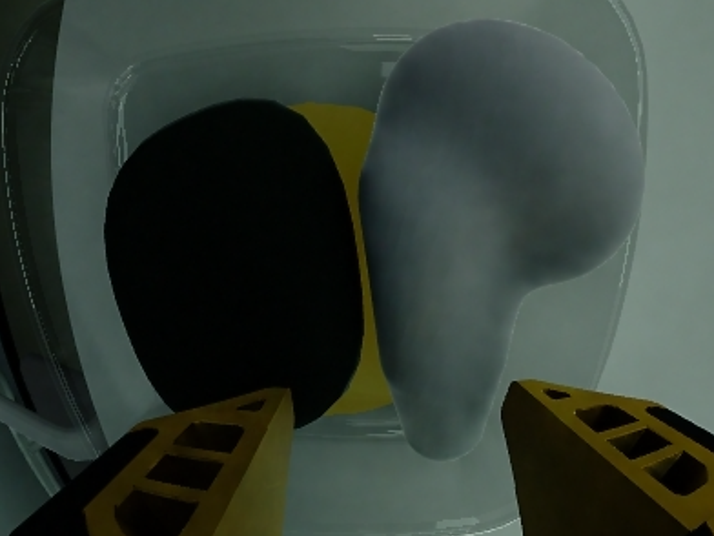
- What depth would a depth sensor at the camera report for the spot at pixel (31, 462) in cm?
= 53
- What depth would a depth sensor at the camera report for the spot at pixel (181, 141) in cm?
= 8
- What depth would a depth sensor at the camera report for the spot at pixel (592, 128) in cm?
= 5
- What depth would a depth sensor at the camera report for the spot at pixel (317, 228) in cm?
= 9
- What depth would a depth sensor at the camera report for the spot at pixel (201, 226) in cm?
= 9
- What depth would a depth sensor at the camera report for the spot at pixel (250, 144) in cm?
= 8
